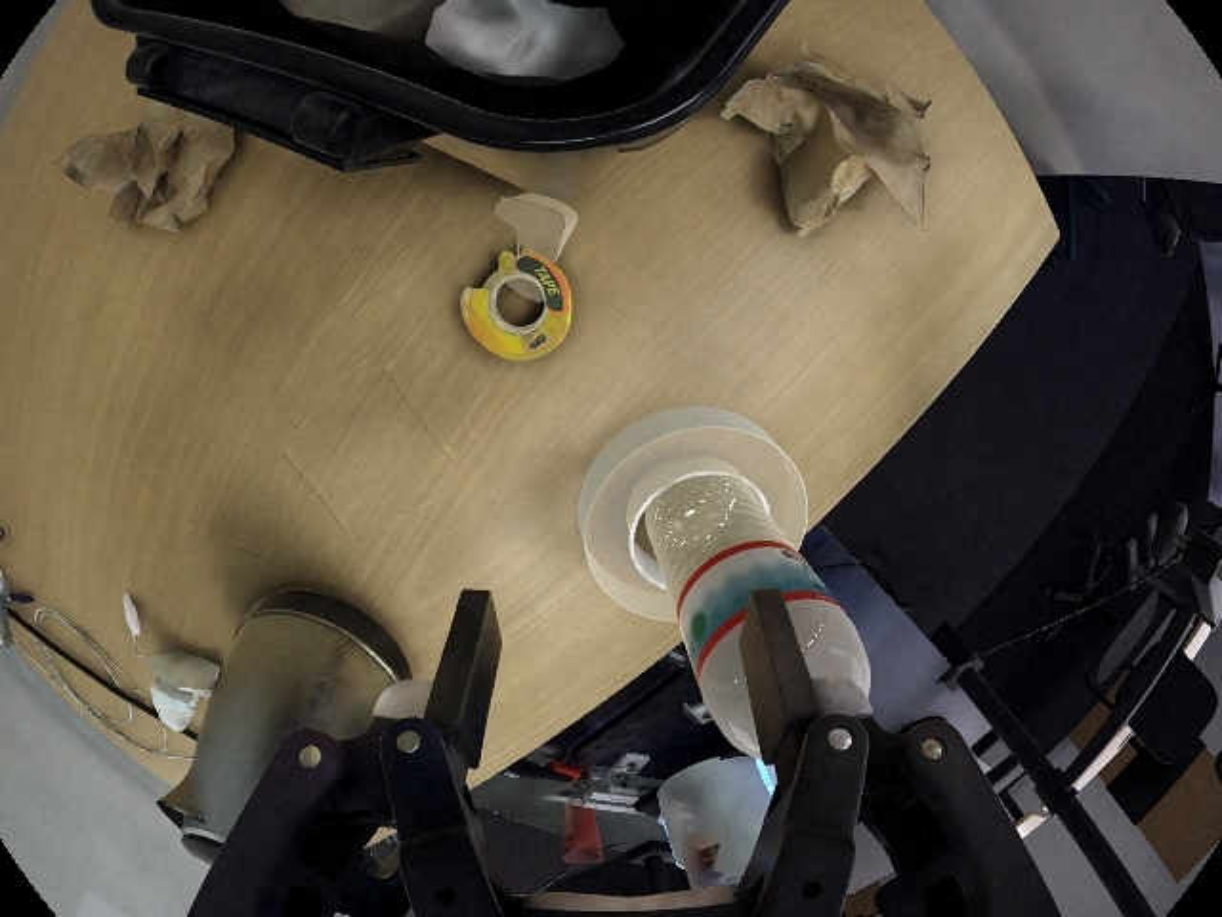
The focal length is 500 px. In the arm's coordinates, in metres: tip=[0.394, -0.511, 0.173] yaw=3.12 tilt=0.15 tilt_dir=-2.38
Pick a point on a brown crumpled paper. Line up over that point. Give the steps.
Brown crumpled paper: at (837, 153)
Where the gripper would land: (584, 418)
Error right in the picture: about 0.117 m
Error up in the picture: about 0.144 m
Picture right, in the arm's axes = (cos(yaw), sin(yaw)) = (cos(3.12), sin(3.12)) = (-1.000, 0.022)
Picture up, in the arm's axes = (-sin(yaw), cos(yaw)) = (-0.022, -1.000)
Move = error right * picture right + error up * picture up = 0.117 * (-1.000, 0.022) + 0.144 * (-0.022, -1.000) = (-0.120, -0.141) m
Goal = tip + move = (0.394, -0.511) + (-0.120, -0.141) = (0.274, -0.652) m
Distance to move = sqrt((-0.120)^2 + (-0.141)^2) = 0.185 m
Lined up before moving (within 0.02 m)? 0.185 >= 0.02, so no
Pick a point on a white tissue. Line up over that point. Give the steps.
White tissue: at (564, 42)
Where the gripper would land: (584, 418)
Error right in the picture: about -0.011 m
Error up in the picture: about 0.166 m
Picture right, in the arm's axes = (cos(yaw), sin(yaw)) = (cos(3.12), sin(3.12)) = (-1.000, 0.022)
Picture up, in the arm's axes = (-sin(yaw), cos(yaw)) = (-0.022, -1.000)
Move = error right * picture right + error up * picture up = -0.011 * (-1.000, 0.022) + 0.166 * (-0.022, -1.000) = (0.007, -0.166) m
Goal = tip + move = (0.394, -0.511) + (0.007, -0.166) = (0.401, -0.677) m
Distance to move = sqrt(0.007^2 + (-0.166)^2) = 0.166 m
Lined up before moving (within 0.02 m)? 0.166 >= 0.02, so no
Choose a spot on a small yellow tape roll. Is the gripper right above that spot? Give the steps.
Small yellow tape roll: at (529, 228)
Where the gripper would land: (584, 418)
Error right in the picture: about -0.025 m
Error up in the picture: about 0.100 m
Picture right, in the arm's axes = (cos(yaw), sin(yaw)) = (cos(3.12), sin(3.12)) = (-1.000, 0.022)
Picture up, in the arm's axes = (-sin(yaw), cos(yaw)) = (-0.022, -1.000)
Move = error right * picture right + error up * picture up = -0.025 * (-1.000, 0.022) + 0.100 * (-0.022, -1.000) = (0.023, -0.101) m
Goal = tip + move = (0.394, -0.511) + (0.023, -0.101) = (0.417, -0.612) m
Distance to move = sqrt(0.023^2 + (-0.101)^2) = 0.104 m
Lined up (within 0.02 m)? 0.104 >= 0.02, so no
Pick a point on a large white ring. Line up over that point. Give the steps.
Large white ring: at (745, 455)
Where the gripper would land: (584, 418)
Error right in the picture: about 0.081 m
Error up in the picture: about -0.013 m
Picture right, in the arm's axes = (cos(yaw), sin(yaw)) = (cos(3.12), sin(3.12)) = (-1.000, 0.022)
Picture up, in the arm's axes = (-sin(yaw), cos(yaw)) = (-0.022, -1.000)
Move = error right * picture right + error up * picture up = 0.081 * (-1.000, 0.022) + (-0.013) * (-0.022, -1.000) = (-0.081, 0.015) m
Goal = tip + move = (0.394, -0.511) + (-0.081, 0.015) = (0.313, -0.496) m
Distance to move = sqrt((-0.081)^2 + 0.015^2) = 0.082 m
Lined up before moving (within 0.02 m)? 0.082 >= 0.02, so no
